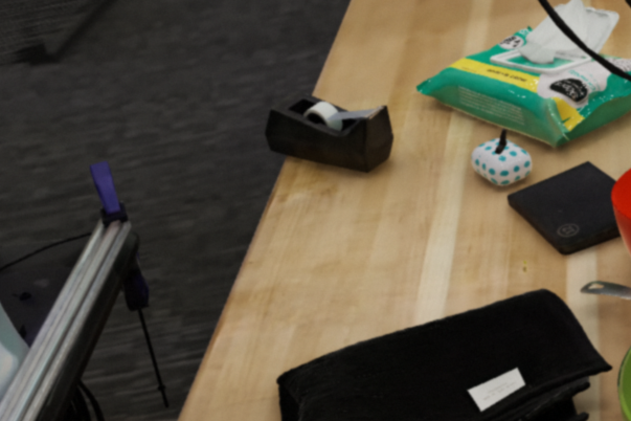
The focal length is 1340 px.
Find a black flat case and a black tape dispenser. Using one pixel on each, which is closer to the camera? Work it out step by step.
Black flat case: pixel (566, 214), depth ~ 124.7 cm
Black tape dispenser: pixel (331, 126), depth ~ 142.7 cm
Comparison: 124.7 < 142.7
Closer to the camera: black flat case
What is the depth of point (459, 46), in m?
1.681
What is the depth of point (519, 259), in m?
1.219
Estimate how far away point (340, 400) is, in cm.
98.5
